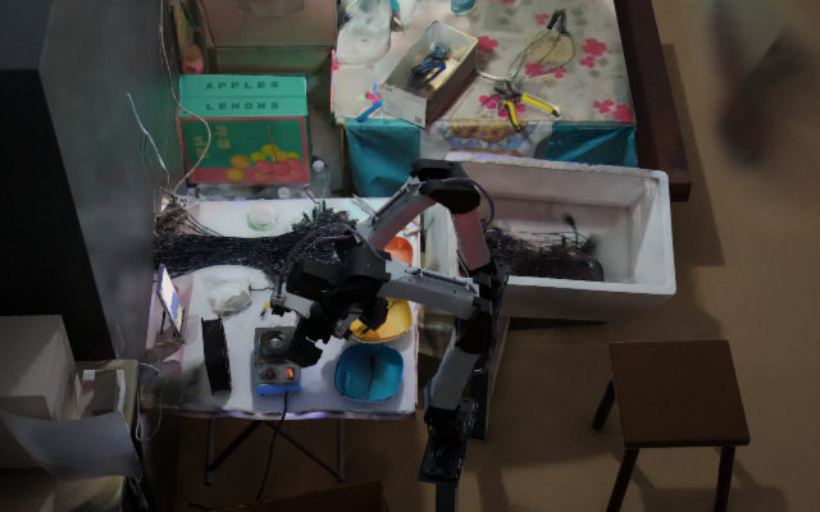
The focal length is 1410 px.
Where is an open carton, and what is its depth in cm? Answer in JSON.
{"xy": [409, 94], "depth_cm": 337.4}
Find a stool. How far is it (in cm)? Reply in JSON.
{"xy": [701, 405], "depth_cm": 313.8}
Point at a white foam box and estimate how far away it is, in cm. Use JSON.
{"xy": [633, 240], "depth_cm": 361.4}
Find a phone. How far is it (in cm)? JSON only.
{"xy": [164, 282], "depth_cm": 292.1}
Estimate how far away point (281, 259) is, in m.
3.16
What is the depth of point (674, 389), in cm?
316.5
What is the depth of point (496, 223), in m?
3.53
